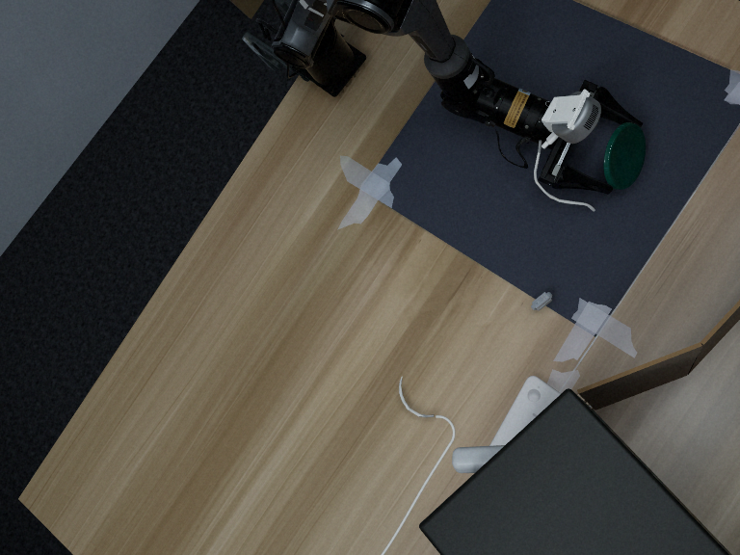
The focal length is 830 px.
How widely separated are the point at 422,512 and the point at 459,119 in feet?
1.836

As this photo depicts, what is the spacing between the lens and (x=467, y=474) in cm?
111.8

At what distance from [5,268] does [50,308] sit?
20.5cm

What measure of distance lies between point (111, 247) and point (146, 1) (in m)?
0.651

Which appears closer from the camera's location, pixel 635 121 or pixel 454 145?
pixel 635 121

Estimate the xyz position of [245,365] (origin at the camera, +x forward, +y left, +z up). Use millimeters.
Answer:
(1252, 187, -132)

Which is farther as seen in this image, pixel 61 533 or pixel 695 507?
pixel 61 533

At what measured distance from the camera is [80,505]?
1.290 metres

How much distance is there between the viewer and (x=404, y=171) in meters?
1.235

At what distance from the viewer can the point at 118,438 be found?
4.241ft

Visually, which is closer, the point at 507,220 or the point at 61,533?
the point at 507,220

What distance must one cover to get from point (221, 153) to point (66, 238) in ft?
1.652

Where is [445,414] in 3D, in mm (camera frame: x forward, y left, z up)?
(1144, -104, -188)

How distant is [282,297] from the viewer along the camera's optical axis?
4.119 feet

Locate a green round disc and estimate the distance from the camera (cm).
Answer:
(622, 157), 109.0 cm

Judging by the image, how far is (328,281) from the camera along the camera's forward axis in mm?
1238

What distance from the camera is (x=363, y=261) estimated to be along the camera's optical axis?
1.227 m

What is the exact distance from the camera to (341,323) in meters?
1.218
